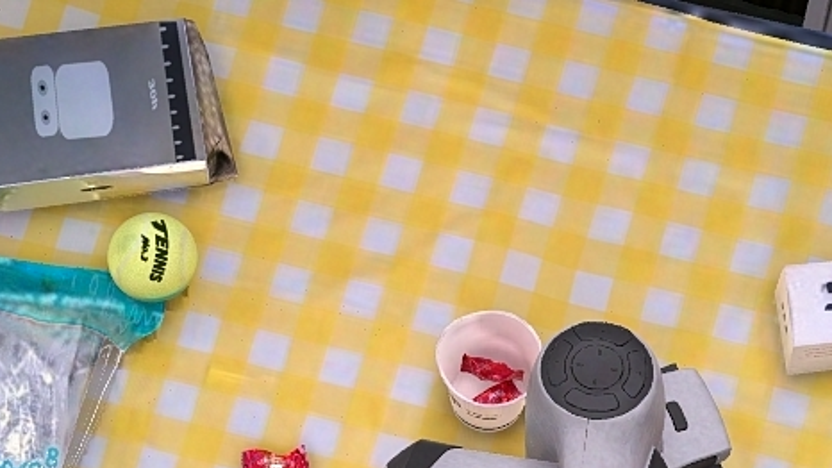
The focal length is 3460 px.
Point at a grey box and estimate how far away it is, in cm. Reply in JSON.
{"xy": [75, 104], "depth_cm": 256.7}
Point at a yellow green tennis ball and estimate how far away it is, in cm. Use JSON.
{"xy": [154, 252], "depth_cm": 250.9}
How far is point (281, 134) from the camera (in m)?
2.614
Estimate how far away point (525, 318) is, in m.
2.569
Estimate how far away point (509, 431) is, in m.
2.539
